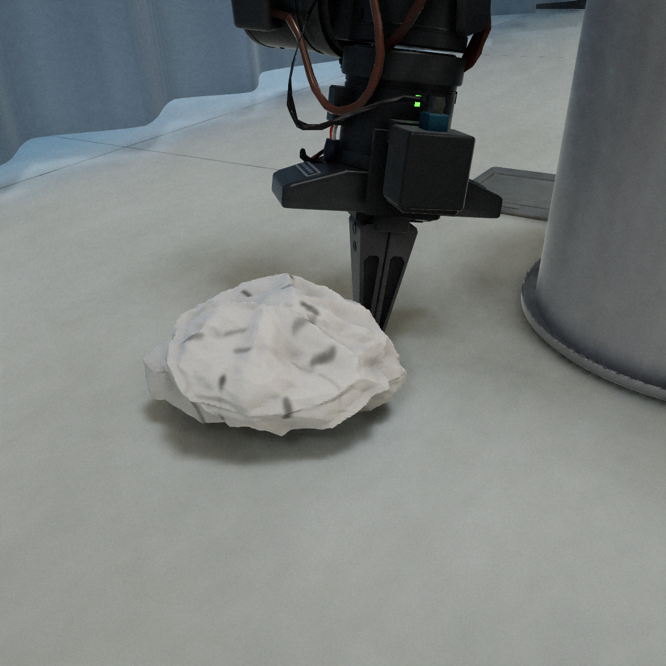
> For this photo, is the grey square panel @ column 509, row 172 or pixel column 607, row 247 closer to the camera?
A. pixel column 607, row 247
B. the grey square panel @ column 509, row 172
A
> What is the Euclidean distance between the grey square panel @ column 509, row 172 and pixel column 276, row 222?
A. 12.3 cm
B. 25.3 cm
B
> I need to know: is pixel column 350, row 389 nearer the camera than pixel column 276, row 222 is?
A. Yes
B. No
A
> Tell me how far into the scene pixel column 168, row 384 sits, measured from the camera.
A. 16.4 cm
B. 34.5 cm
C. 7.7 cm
B
